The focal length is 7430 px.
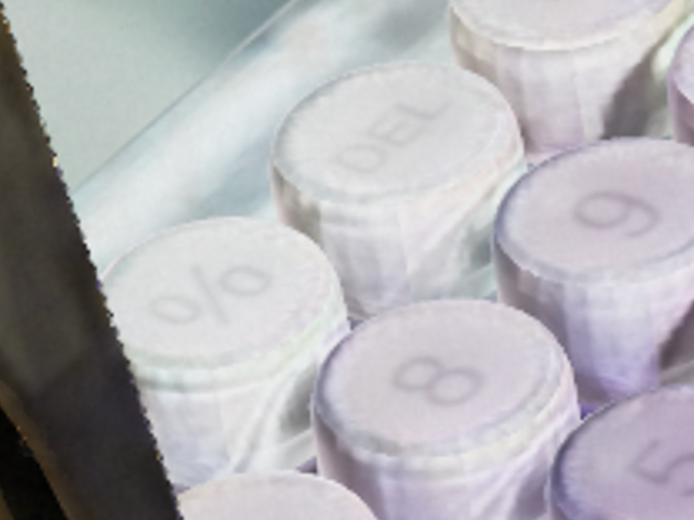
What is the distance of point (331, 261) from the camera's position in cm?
51.3

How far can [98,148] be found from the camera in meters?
0.53

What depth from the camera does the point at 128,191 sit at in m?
0.53

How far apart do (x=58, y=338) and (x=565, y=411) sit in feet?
0.17

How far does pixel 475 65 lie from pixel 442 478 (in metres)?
0.05

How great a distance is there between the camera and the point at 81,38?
540 mm

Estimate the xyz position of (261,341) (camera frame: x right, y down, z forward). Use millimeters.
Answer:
(-6, 5, 497)

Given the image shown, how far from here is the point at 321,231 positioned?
0.51 meters

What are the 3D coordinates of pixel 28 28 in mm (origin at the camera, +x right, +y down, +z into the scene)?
(-23, -17, 541)

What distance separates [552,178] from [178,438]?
32mm

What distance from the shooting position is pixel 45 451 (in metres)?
0.45

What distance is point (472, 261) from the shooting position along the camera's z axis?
1.681ft

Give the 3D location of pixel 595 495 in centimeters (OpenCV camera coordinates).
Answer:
(1.6, 1.5, 47.9)

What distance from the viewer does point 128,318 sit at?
50.2cm

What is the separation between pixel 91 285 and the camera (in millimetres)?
452
